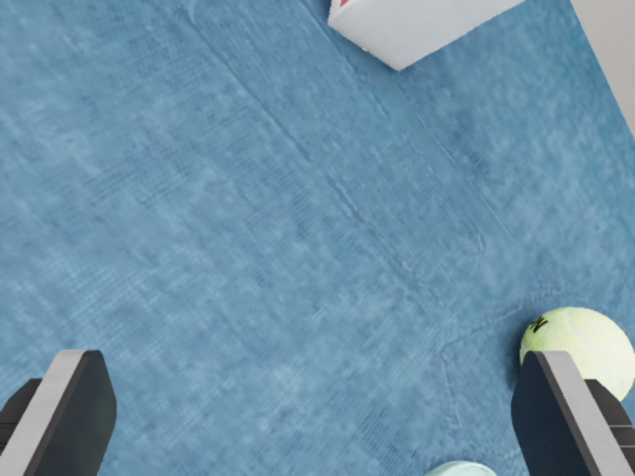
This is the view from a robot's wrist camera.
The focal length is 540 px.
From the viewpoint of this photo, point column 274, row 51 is 28.3 centimeters away.
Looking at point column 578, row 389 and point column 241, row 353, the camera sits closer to point column 578, row 389.
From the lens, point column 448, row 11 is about 27.7 centimeters away.
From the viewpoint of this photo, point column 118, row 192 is 22.7 centimeters away.
